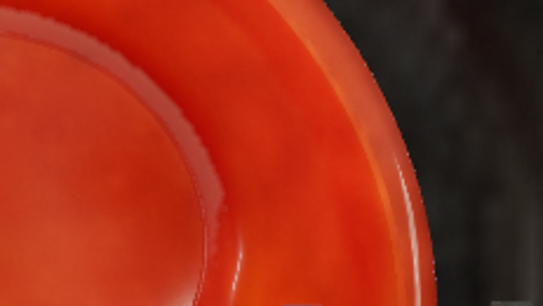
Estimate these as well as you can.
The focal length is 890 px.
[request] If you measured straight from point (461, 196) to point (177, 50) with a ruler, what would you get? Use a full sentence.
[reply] The actual distance between point (461, 196) and point (177, 50) is close to 2.7 in.
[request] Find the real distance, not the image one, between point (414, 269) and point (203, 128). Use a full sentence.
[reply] The actual distance between point (414, 269) and point (203, 128) is close to 2.4 in.
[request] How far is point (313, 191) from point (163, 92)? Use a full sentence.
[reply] The distance of point (313, 191) from point (163, 92) is about 1.5 in.
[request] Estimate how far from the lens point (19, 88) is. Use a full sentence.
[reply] Along the camera's viewing axis, point (19, 88) is 7.1 in out.
